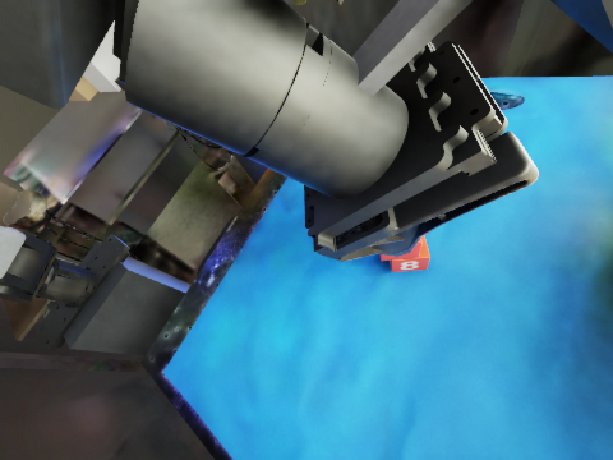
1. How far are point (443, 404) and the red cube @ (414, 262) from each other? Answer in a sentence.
It comes to 105 millimetres.
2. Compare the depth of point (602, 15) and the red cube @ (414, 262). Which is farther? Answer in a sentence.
The farther one is the red cube @ (414, 262).
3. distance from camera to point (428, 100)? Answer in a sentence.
I'd estimate 113 millimetres.
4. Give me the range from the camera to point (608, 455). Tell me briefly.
About 180 millimetres.
